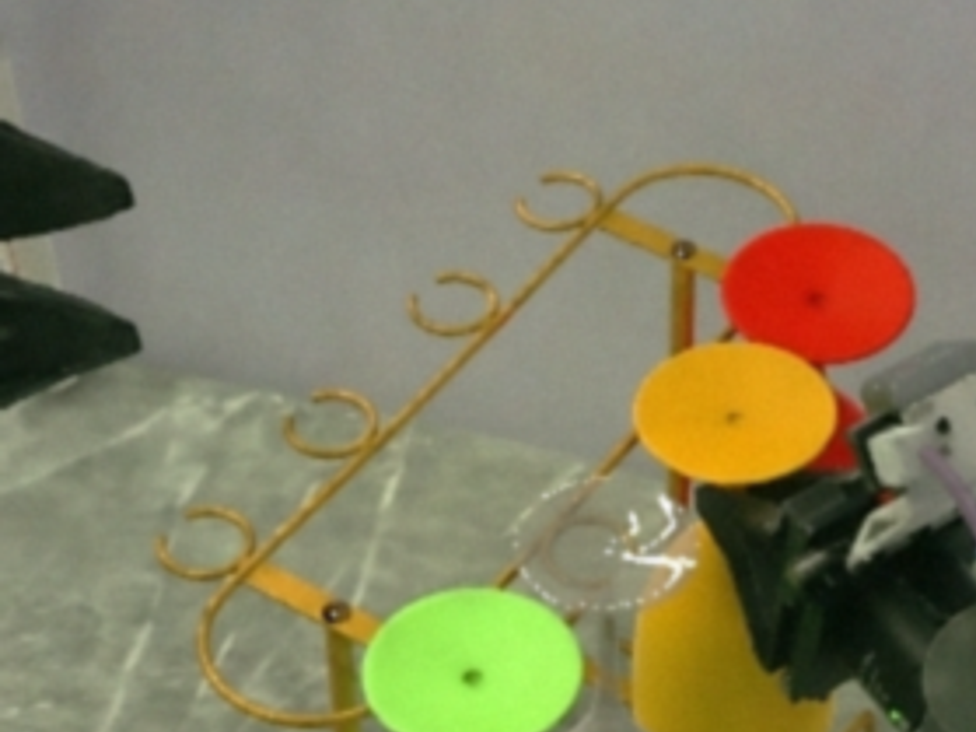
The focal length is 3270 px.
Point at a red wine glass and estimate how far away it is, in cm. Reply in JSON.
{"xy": [799, 302], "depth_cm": 127.1}
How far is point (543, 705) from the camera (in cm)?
111.9
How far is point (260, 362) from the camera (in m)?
1.70
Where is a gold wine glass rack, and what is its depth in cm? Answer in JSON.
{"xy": [687, 264], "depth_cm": 128.6}
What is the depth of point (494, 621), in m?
1.14
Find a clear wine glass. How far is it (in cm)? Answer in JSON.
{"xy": [592, 555], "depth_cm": 116.8}
